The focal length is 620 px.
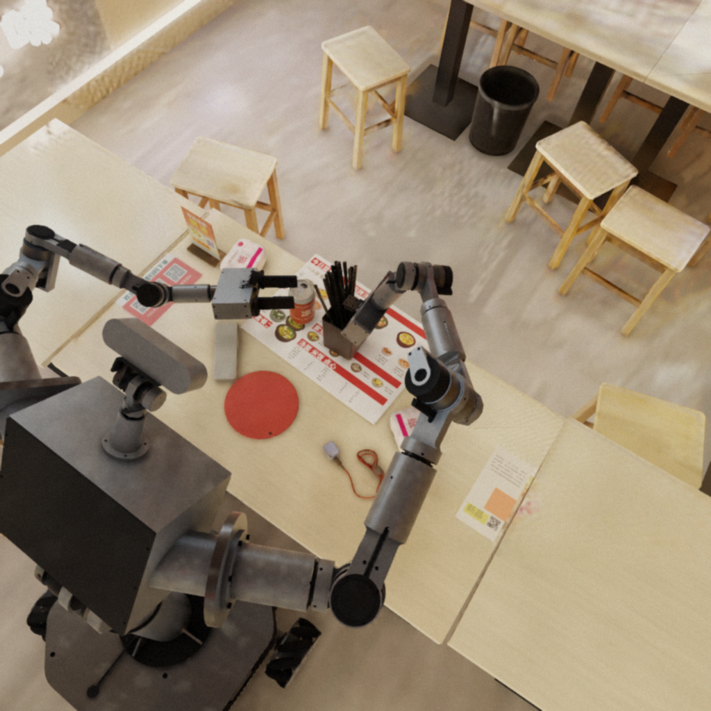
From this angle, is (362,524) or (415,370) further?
(362,524)

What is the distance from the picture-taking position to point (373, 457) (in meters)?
1.433

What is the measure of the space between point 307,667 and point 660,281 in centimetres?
175.7

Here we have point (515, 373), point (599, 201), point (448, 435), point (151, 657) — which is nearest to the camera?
point (448, 435)

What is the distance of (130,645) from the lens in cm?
160.1

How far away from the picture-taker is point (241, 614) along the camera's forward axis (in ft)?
5.437

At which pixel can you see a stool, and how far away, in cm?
[237, 187], 219.0 cm

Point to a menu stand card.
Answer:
[201, 243]

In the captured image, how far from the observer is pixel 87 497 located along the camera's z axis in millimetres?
872

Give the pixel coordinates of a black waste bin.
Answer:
(495, 123)

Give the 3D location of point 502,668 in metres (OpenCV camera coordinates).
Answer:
(0.292, 0.623, 1.241)

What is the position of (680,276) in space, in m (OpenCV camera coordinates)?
(1.384, -0.336, 2.657)

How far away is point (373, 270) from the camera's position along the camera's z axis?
259.2 centimetres

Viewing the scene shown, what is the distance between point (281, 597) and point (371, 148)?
241.6 centimetres

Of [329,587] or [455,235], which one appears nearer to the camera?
[329,587]

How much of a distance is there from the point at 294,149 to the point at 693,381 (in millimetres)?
1974

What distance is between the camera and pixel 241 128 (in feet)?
9.633

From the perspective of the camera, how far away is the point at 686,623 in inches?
51.10

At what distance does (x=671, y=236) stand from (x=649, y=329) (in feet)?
1.537

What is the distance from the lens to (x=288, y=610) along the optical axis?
6.435 feet
